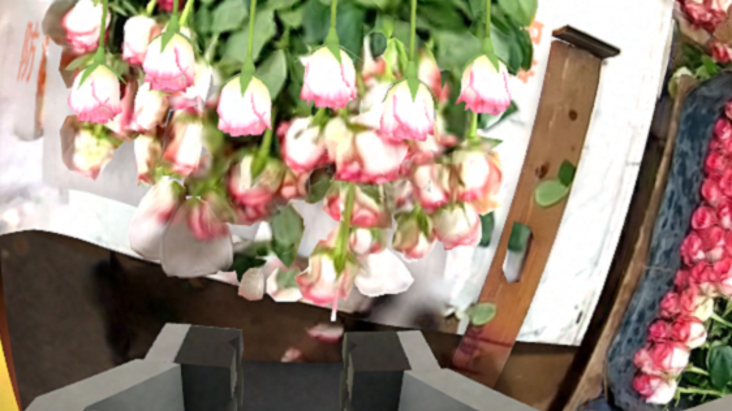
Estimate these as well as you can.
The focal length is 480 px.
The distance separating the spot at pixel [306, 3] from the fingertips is 35 centimeters.
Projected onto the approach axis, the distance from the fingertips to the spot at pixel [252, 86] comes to 25 centimeters.
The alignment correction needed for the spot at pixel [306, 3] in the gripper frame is 1 centimeter right and 14 centimeters up.
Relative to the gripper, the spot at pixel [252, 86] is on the left.
